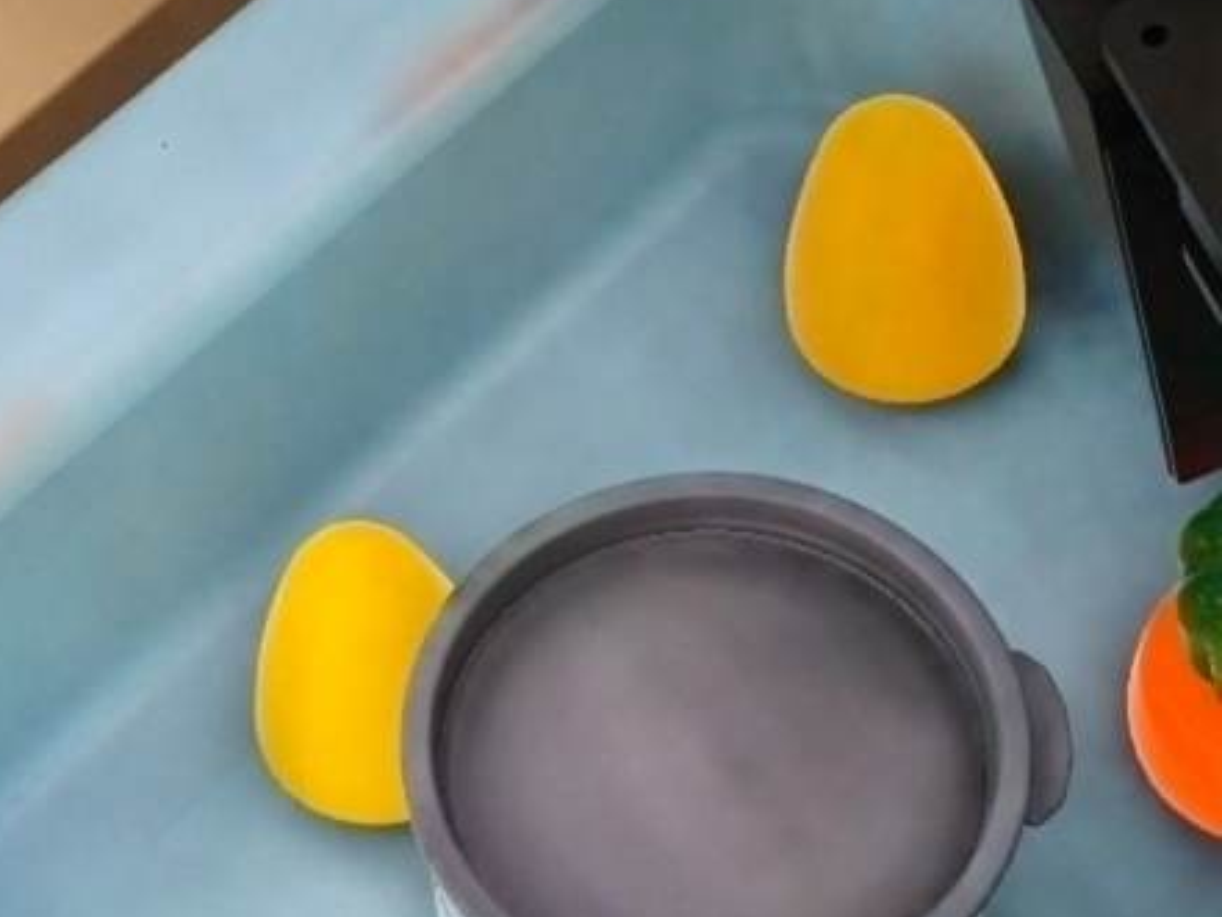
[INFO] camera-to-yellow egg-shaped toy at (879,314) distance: 13.6 in.
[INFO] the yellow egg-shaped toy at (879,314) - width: 1.2 in.
